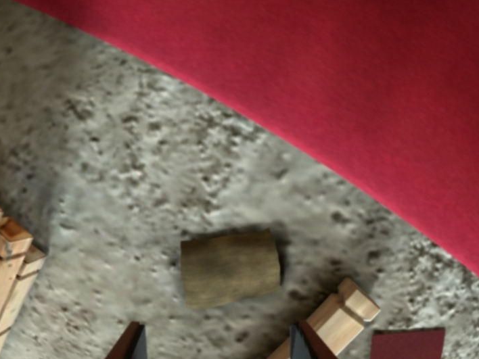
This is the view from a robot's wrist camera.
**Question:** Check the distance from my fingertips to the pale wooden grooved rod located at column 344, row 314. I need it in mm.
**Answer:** about 87 millimeters

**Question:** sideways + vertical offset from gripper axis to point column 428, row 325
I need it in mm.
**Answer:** 163 millimeters right and 28 millimeters down

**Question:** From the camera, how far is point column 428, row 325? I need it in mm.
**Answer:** about 209 millimeters

